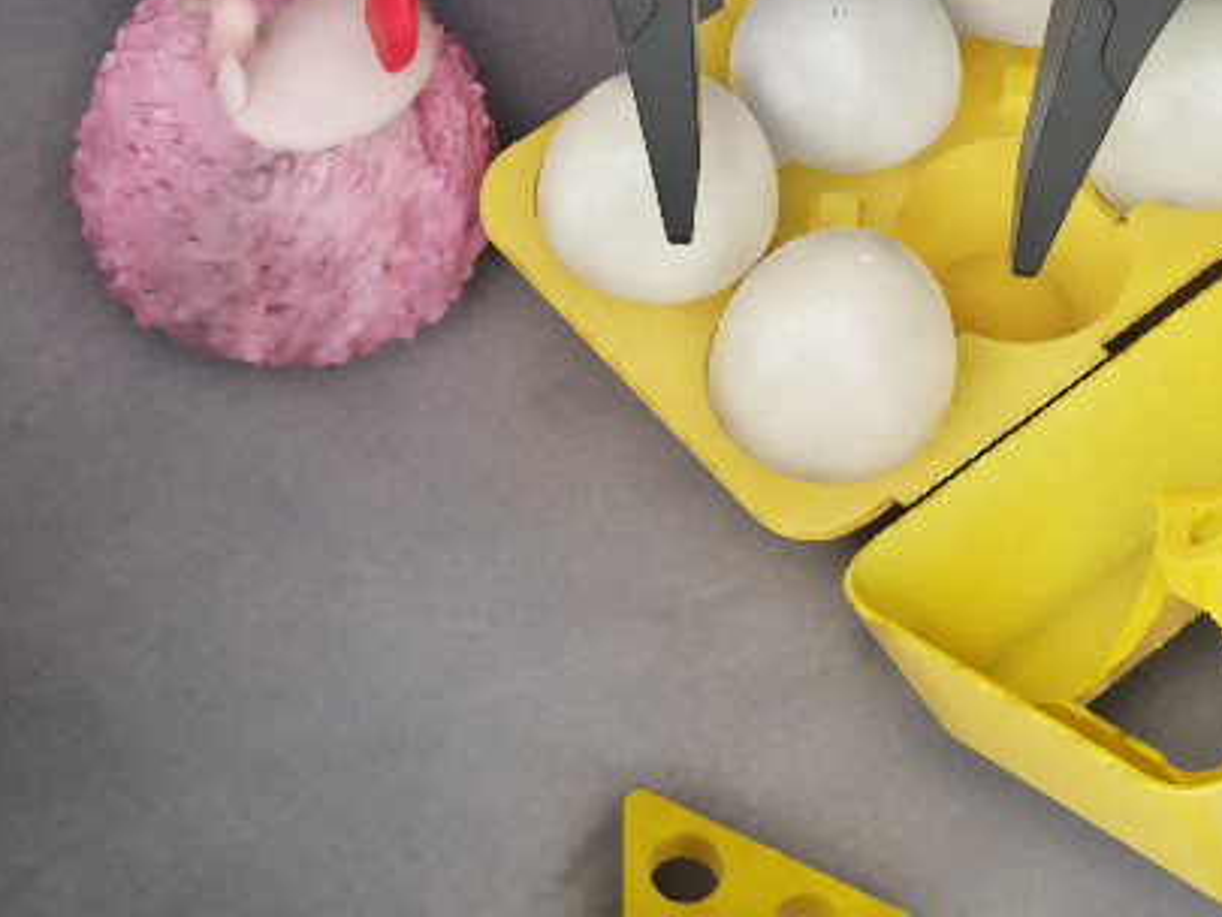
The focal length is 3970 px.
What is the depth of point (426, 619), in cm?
66.3
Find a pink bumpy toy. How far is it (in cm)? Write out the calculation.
Location: (227, 194)
Edge pixels: (78, 203), (485, 112)
Size in the image = √((485 - 78)² + (203 - 112)²) = 417 px
Actual size ≈ 7.0 cm
Distance from the camera = focal length · actual size / size in the image = 3970 · 7.0 / 417 = 66.6 cm
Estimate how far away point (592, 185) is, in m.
0.66
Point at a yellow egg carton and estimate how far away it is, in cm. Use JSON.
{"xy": [1027, 619], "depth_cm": 67.5}
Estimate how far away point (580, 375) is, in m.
0.69
